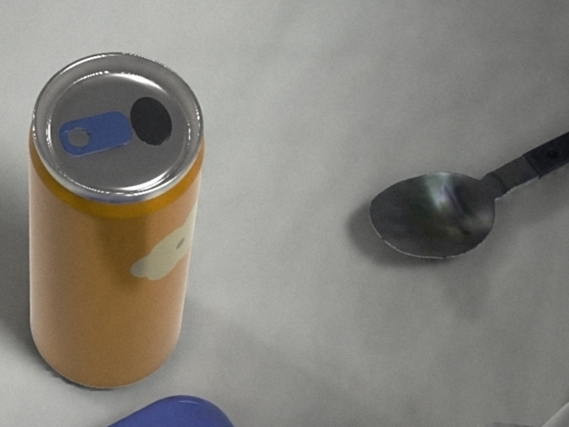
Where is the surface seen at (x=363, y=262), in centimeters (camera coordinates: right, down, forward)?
(3.2, 2.0, 81.7)

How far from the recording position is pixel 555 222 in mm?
836

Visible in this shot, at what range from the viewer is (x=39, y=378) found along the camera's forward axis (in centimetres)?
77.8

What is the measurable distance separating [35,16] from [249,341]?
172 millimetres

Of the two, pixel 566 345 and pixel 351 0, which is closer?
pixel 566 345

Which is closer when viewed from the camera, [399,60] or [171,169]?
[171,169]

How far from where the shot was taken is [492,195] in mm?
829

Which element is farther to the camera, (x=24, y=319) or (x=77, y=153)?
(x=24, y=319)

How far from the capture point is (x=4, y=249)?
803 millimetres

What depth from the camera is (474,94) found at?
86.2 cm

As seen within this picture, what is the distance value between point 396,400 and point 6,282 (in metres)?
0.16

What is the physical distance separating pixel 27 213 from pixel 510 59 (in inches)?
8.54

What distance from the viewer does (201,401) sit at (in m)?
0.73

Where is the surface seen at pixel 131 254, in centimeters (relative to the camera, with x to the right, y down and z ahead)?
(-5.1, 1.4, 68.3)

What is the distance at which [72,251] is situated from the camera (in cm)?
68.6

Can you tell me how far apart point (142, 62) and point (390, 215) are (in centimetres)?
17.1

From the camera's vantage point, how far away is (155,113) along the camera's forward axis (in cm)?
67.2
